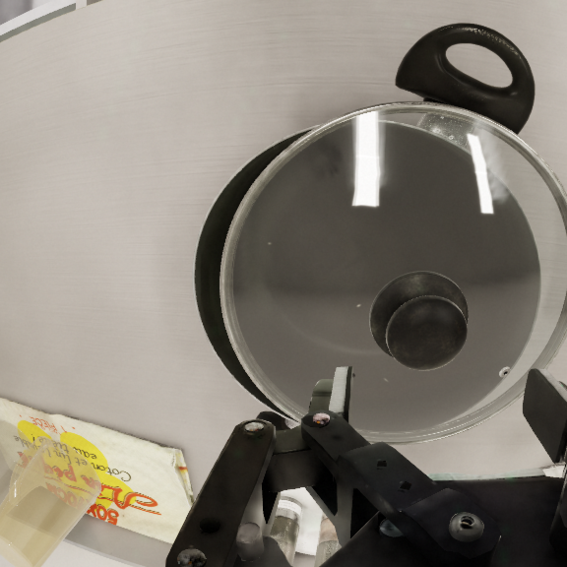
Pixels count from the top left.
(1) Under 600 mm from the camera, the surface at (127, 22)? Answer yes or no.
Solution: yes
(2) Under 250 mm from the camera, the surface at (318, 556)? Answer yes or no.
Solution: no
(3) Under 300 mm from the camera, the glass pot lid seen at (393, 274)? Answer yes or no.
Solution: yes
